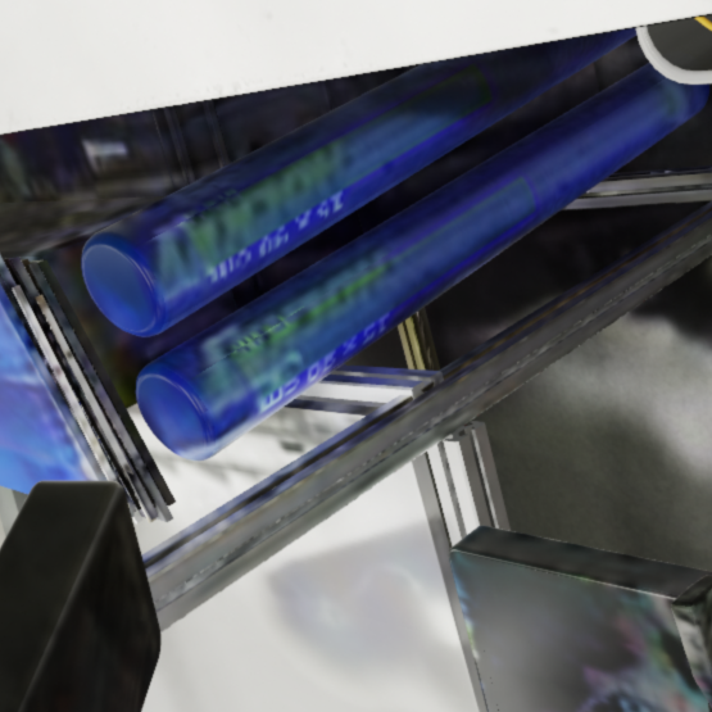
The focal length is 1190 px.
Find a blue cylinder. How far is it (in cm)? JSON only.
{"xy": [205, 223], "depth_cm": 94.6}
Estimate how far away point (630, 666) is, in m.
0.562
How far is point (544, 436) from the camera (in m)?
2.028
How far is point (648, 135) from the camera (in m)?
1.450
